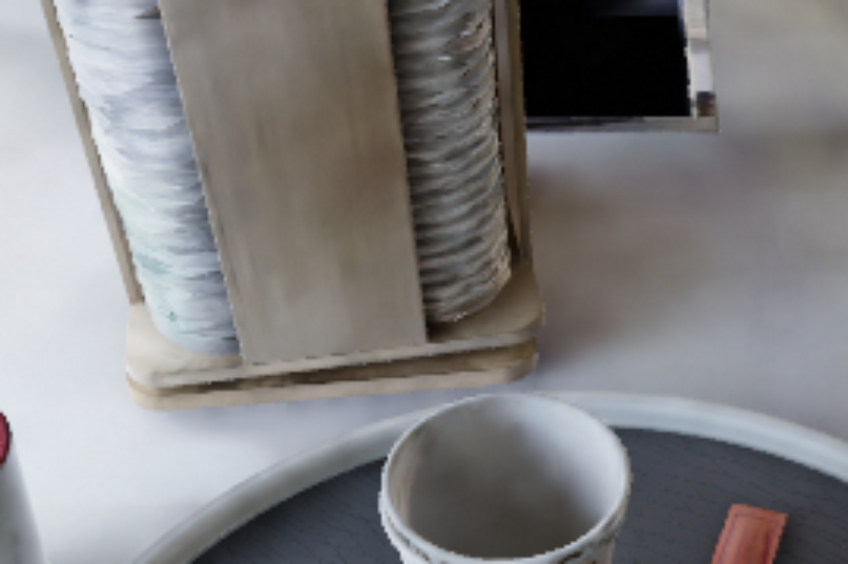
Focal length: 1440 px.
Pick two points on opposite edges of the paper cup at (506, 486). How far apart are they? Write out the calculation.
Physical size: about 8.6 cm
Endpoints: (382, 486), (629, 486)
Size in pixels = 629 - 382 = 247 px
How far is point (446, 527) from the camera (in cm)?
55.6
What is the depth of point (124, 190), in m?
0.685
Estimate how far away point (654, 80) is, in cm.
140.4
